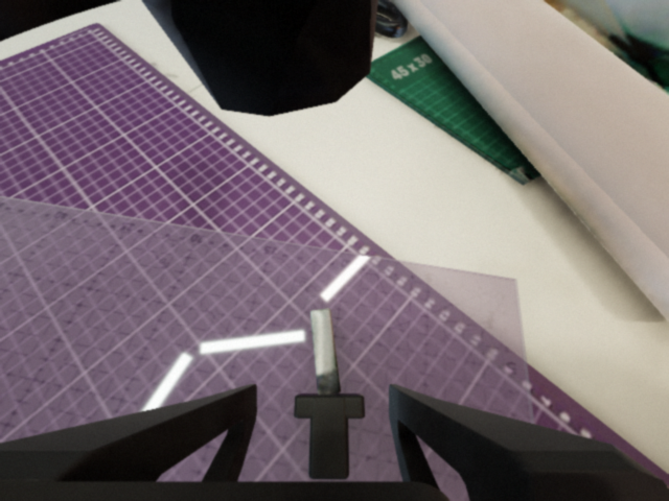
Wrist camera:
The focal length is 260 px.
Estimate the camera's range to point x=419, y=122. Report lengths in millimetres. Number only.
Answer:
219
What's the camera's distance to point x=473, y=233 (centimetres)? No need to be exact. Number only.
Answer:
17
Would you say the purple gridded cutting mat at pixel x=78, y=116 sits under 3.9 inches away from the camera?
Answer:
no
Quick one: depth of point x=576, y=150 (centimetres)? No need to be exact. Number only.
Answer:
15
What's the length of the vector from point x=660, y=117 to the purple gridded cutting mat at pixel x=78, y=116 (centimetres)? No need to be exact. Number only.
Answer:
42
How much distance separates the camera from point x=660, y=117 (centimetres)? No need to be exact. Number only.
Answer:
15
